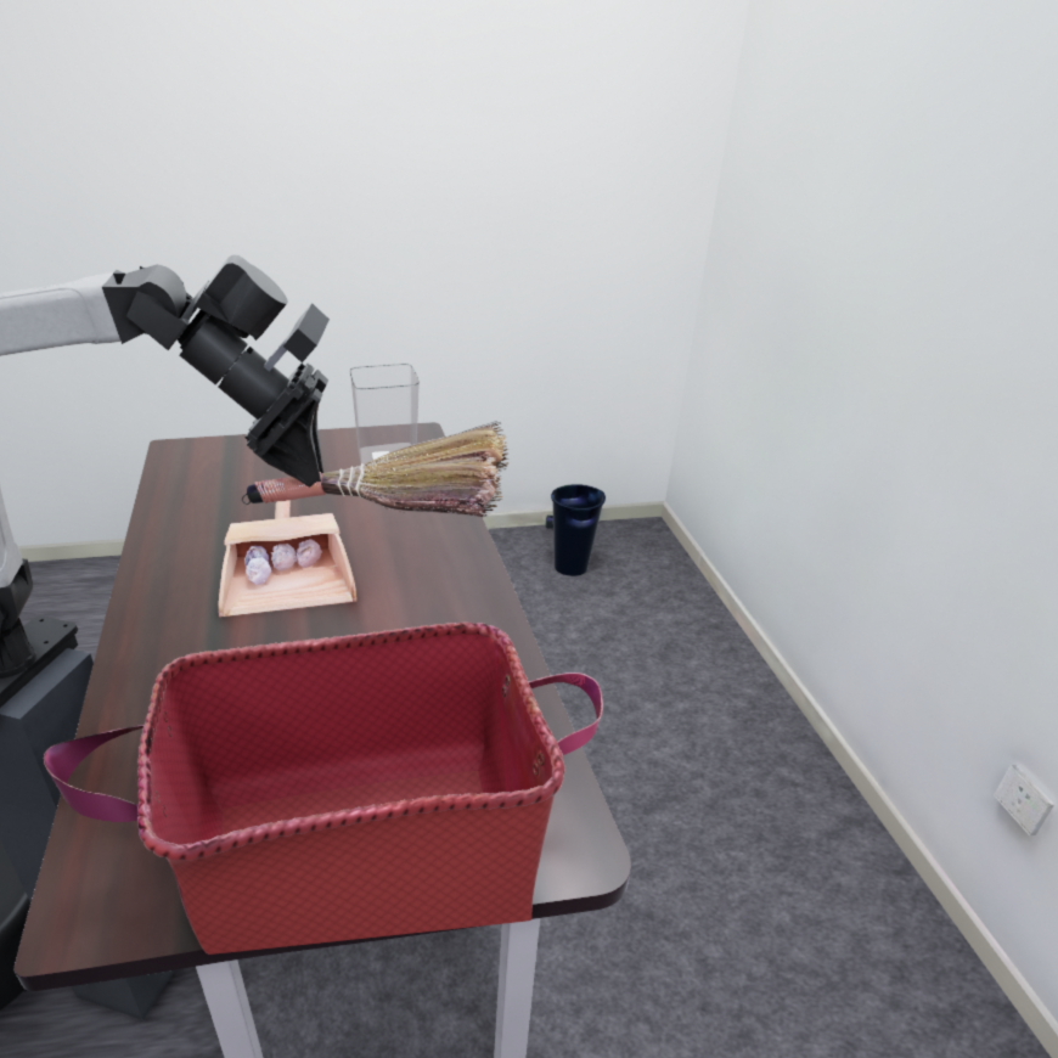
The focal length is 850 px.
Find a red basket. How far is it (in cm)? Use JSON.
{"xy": [409, 827], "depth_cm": 73.8}
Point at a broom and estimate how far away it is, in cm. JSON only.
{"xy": [457, 466], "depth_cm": 94.4}
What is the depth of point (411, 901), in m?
0.794
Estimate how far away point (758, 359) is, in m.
2.211
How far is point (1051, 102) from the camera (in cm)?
128.1
